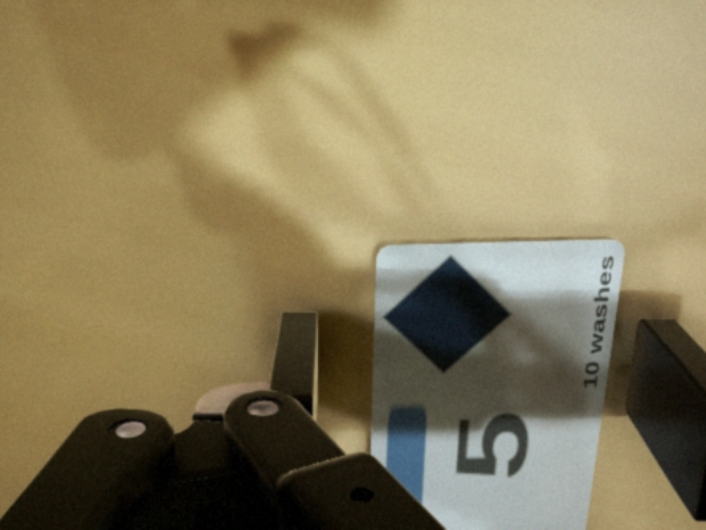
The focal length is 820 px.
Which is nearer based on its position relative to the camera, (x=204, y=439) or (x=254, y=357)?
(x=204, y=439)

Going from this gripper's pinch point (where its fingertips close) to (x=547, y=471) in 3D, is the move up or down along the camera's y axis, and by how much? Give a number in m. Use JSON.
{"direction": "down", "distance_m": 0.027}

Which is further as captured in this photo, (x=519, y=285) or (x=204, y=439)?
(x=519, y=285)

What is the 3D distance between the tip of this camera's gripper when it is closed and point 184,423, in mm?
63

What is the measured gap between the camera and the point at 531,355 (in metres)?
0.169

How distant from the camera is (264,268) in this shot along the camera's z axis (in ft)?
0.537

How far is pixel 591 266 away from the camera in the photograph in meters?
0.162

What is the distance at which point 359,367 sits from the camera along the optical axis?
6.76 inches

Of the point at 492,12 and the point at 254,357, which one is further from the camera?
the point at 254,357

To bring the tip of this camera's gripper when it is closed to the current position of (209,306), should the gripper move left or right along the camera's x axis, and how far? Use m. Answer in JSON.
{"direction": "left", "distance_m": 0.054}

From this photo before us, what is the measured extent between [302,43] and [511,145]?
0.144 ft

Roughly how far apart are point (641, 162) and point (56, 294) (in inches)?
4.68

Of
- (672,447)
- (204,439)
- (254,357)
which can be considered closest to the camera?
(204,439)

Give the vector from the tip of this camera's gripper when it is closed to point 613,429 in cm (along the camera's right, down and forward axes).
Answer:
(3.2, 1.8, 0.6)

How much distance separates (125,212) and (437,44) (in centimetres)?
6.8

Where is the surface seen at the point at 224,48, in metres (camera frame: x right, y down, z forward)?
(-0.024, -0.040, 0.149)

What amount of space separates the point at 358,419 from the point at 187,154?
67 mm

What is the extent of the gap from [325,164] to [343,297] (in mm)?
28

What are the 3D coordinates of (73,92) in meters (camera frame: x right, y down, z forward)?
(-0.052, -0.032, 0.151)

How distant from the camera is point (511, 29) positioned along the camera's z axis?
149 mm

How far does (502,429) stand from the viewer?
0.174 meters

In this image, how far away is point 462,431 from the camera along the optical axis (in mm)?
174

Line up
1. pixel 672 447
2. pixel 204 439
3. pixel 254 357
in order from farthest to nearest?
pixel 254 357 → pixel 672 447 → pixel 204 439

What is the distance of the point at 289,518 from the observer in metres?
0.098

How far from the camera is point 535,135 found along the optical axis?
0.156 m

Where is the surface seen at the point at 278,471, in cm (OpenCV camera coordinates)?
(-0.9, 2.6, 10.4)

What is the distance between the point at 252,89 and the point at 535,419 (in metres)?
0.090
